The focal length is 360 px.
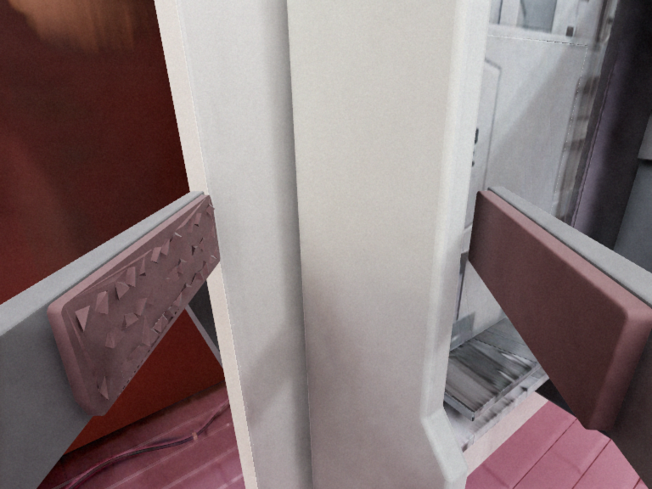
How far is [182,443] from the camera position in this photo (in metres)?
0.86

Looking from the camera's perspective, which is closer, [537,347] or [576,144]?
[537,347]

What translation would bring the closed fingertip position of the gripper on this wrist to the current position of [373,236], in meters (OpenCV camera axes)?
(0.009, 0.002, 0.003)

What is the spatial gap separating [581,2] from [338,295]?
0.20 m

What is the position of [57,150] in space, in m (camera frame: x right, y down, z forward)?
(-0.506, -0.177, 0.680)

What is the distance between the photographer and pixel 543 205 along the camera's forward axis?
227mm

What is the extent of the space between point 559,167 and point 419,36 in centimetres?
19.6

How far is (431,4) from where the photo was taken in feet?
0.23

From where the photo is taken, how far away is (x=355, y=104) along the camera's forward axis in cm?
9.3

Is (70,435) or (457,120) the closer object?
(70,435)

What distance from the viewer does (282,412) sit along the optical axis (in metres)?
0.17

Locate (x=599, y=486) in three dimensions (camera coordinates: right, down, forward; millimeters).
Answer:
(561, 497, 741)

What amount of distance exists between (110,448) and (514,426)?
918mm

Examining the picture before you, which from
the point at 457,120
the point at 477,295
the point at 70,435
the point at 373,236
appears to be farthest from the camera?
the point at 477,295

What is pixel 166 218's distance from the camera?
7.7 cm

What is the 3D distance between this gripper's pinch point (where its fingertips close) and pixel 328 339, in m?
0.06

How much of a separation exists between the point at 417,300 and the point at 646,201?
33.9 centimetres

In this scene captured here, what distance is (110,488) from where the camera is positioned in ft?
2.56

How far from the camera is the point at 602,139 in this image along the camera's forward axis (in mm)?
250

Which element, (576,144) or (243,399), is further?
(576,144)

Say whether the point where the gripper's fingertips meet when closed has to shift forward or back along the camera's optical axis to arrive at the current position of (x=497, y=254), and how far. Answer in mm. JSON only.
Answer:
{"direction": "back", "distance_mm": 19}

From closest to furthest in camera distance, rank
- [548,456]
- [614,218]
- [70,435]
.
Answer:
1. [70,435]
2. [614,218]
3. [548,456]

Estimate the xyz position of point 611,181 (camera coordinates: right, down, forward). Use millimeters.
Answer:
(225, -50, 284)

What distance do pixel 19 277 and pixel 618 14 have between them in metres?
0.94

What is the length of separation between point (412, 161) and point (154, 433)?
3.461 ft

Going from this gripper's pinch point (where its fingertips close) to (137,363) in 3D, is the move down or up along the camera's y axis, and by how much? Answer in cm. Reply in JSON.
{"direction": "down", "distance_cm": 2.5}

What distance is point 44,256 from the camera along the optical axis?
0.72 metres
